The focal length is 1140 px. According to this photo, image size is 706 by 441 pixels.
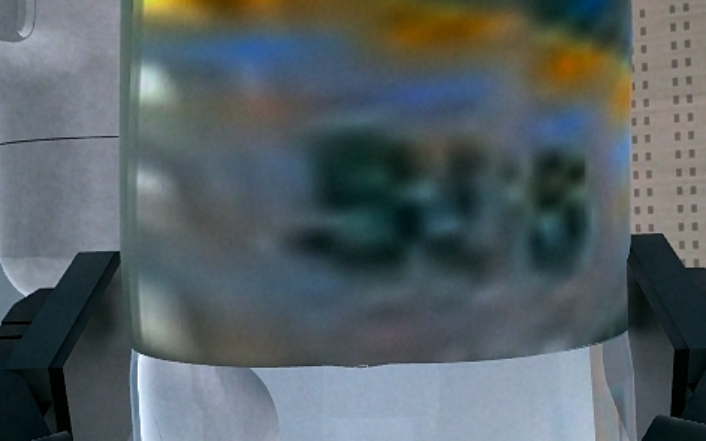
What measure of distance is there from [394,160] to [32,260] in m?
0.564

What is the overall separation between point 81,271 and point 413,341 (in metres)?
0.049

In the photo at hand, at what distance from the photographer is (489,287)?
0.122 metres

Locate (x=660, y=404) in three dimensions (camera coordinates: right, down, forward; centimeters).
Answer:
(3.4, 2.0, 12.6)

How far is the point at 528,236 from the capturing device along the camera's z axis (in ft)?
0.406

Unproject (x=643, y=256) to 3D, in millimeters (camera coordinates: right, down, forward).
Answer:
(36, 4, 143)

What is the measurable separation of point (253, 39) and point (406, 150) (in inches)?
0.79

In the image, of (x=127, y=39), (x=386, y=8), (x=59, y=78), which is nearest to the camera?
(x=386, y=8)

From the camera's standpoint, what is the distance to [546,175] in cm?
12.5

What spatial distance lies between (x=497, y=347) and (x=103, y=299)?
49 mm

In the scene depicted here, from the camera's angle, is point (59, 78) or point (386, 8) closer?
point (386, 8)

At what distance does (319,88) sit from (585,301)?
1.54 inches

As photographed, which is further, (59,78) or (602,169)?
(59,78)

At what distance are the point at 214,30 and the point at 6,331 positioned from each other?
0.152 ft

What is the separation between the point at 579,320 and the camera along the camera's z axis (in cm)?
12.9

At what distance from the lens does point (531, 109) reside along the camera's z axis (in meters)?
0.123

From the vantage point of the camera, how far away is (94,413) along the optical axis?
0.438 ft

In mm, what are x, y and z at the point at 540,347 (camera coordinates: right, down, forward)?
(21, 14, 125)

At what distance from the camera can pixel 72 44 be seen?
63.8 cm

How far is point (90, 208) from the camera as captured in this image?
2.116 feet

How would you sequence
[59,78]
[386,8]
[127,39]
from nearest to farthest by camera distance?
1. [386,8]
2. [127,39]
3. [59,78]

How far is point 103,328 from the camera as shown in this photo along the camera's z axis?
5.47 inches

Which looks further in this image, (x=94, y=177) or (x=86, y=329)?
(x=94, y=177)
